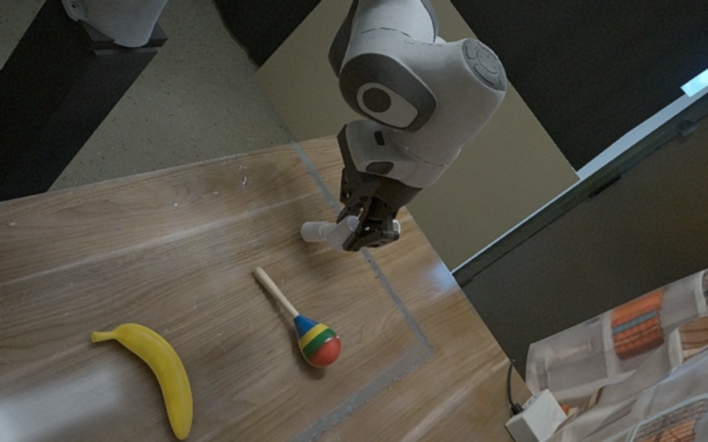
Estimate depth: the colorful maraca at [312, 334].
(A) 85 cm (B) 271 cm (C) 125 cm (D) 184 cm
(C) 125 cm
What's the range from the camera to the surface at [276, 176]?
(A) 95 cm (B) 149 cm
(B) 149 cm
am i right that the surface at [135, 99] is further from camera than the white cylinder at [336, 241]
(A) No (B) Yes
(B) Yes
